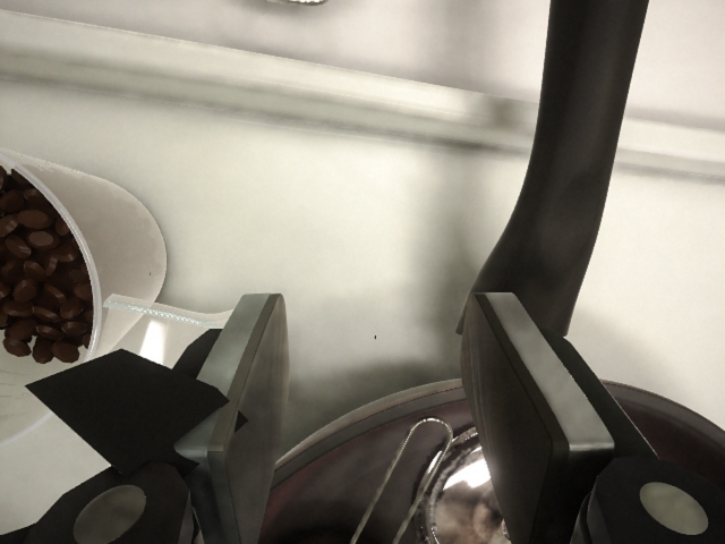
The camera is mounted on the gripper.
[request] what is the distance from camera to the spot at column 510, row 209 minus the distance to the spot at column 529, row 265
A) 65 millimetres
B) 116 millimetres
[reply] A)
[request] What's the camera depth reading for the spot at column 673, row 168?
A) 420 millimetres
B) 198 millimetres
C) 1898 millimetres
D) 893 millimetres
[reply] B)
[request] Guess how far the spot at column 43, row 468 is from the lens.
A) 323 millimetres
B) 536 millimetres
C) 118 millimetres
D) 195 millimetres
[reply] D)
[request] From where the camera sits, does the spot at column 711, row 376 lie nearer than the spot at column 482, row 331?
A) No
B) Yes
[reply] A)
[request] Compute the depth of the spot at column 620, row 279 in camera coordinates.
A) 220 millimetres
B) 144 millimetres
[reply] A)
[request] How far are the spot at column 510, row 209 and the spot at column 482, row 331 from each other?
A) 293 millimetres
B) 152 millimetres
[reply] B)
